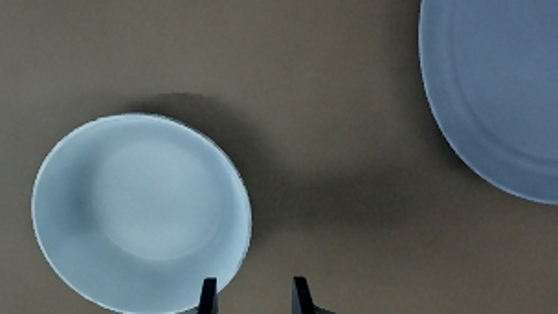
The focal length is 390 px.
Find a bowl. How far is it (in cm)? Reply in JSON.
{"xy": [169, 188], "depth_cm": 24.6}
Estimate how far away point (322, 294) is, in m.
0.280
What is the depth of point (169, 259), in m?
0.262
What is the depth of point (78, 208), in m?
0.244
